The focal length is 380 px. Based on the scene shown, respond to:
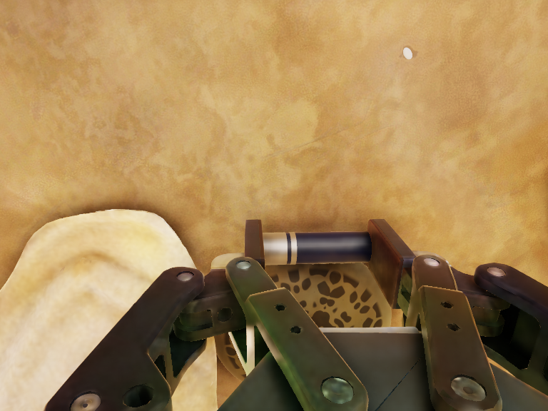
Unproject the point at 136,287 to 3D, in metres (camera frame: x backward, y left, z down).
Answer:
(-0.170, 0.062, 0.037)

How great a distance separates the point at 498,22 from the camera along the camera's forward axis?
157 millimetres

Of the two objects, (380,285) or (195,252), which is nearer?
(380,285)

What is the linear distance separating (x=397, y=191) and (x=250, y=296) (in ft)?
0.350

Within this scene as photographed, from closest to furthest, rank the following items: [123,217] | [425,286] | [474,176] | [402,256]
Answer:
[425,286]
[402,256]
[123,217]
[474,176]

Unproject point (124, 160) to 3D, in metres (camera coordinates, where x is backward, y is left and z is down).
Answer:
(-0.162, 0.065, -0.019)

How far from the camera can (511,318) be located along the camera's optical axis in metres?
0.127

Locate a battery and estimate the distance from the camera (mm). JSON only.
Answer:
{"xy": [302, 245], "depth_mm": 163}

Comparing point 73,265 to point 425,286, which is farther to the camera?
point 73,265

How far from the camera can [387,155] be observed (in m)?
0.174

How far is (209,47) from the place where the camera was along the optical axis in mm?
149

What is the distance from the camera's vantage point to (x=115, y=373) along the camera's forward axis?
8.0 centimetres

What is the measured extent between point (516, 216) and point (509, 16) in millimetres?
92

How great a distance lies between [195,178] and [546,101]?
15.8 cm

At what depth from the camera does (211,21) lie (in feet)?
0.477

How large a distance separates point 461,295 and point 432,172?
88 millimetres

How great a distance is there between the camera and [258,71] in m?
0.154

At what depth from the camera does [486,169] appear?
181 mm
